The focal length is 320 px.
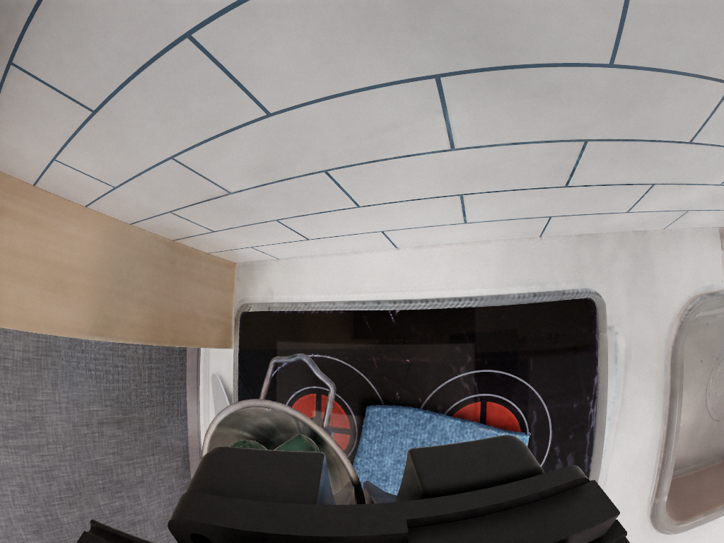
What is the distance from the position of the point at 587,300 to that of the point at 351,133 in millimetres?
171

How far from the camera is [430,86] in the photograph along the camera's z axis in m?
0.07

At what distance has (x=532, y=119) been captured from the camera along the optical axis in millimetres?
82

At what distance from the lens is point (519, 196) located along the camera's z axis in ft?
0.44

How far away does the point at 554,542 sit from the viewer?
2.3 centimetres

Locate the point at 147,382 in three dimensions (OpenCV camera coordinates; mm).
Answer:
(-232, 120, 278)

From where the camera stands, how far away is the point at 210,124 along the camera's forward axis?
3.44 inches

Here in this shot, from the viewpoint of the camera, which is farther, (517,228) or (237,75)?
(517,228)

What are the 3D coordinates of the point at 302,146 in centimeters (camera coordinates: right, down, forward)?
(-2.0, -4.3, 10.4)

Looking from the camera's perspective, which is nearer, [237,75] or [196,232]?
[237,75]

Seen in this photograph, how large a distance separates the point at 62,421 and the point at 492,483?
336mm

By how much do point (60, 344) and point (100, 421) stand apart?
86 millimetres

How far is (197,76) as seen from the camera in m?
0.07

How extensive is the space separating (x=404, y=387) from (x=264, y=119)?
0.17 m

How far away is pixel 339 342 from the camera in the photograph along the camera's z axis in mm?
218

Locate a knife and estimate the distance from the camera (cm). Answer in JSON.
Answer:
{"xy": [220, 392], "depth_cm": 24.5}

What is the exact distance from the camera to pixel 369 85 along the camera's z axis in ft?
0.25

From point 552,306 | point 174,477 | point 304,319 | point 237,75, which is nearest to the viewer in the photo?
point 237,75
